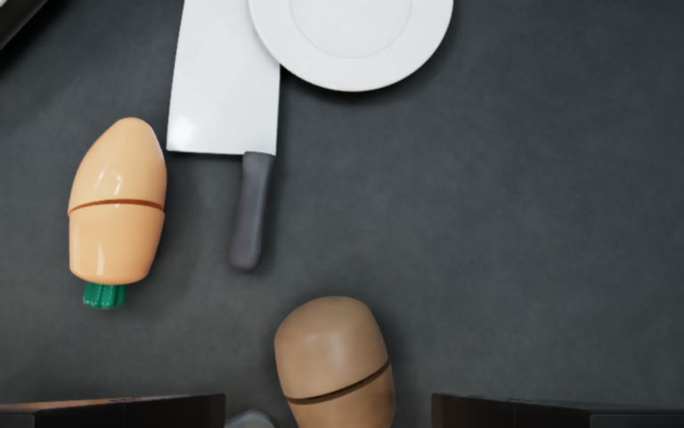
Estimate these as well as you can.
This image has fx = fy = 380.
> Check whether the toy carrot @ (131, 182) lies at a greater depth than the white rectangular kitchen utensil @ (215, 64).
nope
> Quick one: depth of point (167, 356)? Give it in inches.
Its depth is about 7 in.
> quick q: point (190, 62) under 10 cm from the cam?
nope
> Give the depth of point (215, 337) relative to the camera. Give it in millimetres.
Its depth is about 181 mm.
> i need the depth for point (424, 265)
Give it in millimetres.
About 183 mm from the camera.
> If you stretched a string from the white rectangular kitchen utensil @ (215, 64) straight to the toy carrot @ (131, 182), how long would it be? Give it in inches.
Just about 3 in.
